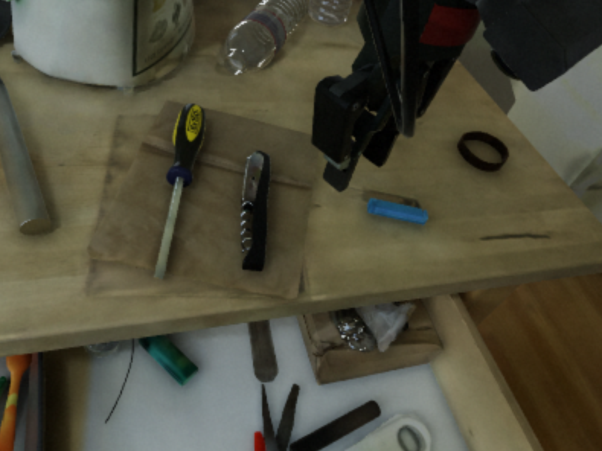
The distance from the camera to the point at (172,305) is 339 millimetres.
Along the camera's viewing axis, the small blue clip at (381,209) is 434 millimetres out.
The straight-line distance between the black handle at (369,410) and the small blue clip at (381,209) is 220 millimetres.
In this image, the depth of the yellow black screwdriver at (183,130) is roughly 421 millimetres.
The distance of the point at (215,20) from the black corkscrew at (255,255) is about 398 millimetres.
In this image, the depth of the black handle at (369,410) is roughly 500 millimetres.
